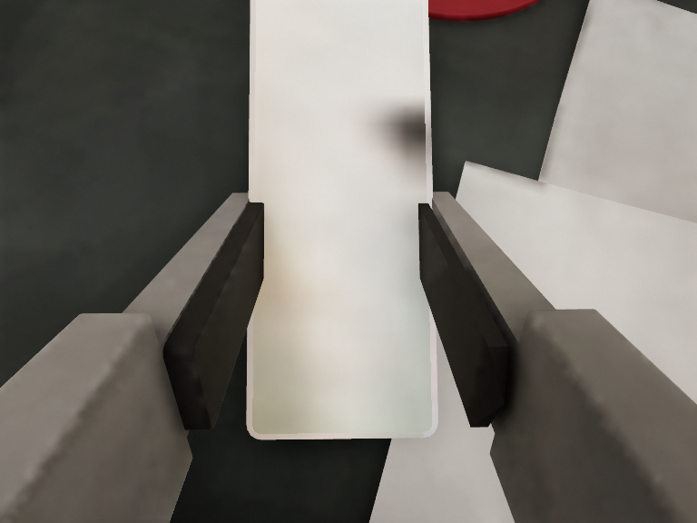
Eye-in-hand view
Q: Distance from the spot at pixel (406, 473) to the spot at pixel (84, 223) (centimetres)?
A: 9.7 cm.
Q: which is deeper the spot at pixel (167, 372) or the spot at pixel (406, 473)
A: The spot at pixel (406, 473).
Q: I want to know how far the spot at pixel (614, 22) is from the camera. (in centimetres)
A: 11.7 cm.
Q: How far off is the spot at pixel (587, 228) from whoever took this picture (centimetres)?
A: 9.8 cm.
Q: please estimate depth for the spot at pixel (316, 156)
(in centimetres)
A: 7.6 cm.
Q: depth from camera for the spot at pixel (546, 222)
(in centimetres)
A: 9.9 cm.
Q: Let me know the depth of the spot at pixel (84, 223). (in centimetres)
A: 9.9 cm.
